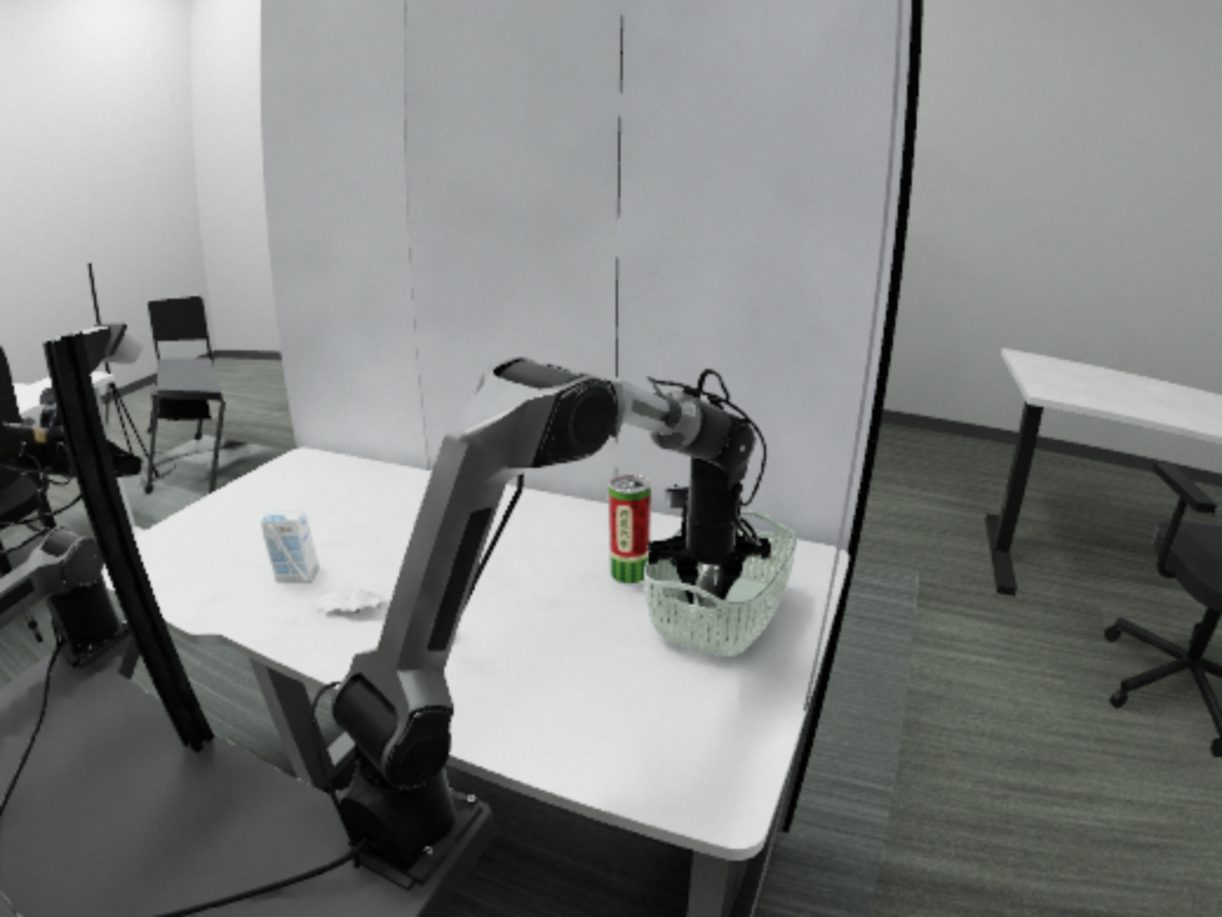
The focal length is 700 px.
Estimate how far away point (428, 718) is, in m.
0.484
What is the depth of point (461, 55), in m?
0.934
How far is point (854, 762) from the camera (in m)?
1.627
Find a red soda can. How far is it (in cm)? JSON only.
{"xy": [621, 556], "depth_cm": 95.3}
